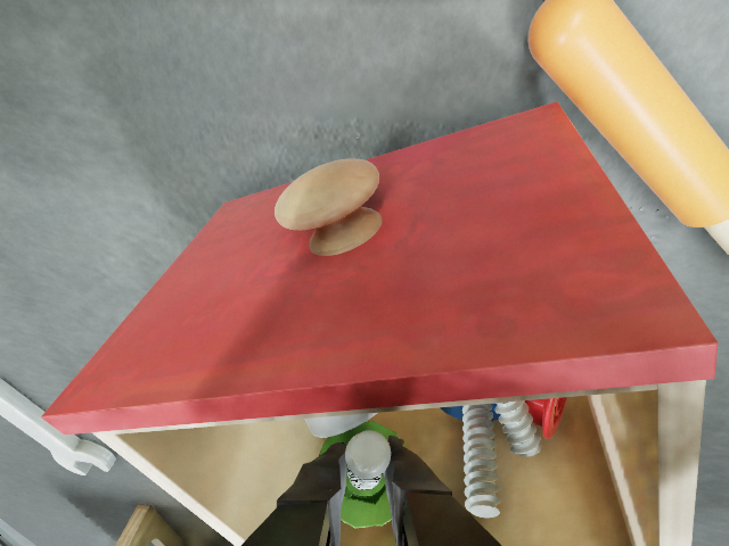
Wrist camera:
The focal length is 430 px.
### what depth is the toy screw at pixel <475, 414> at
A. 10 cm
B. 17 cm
B

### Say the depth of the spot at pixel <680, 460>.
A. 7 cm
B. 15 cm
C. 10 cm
A

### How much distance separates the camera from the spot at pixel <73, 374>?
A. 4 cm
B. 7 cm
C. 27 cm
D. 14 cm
C

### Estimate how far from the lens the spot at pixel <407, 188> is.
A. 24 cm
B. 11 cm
B

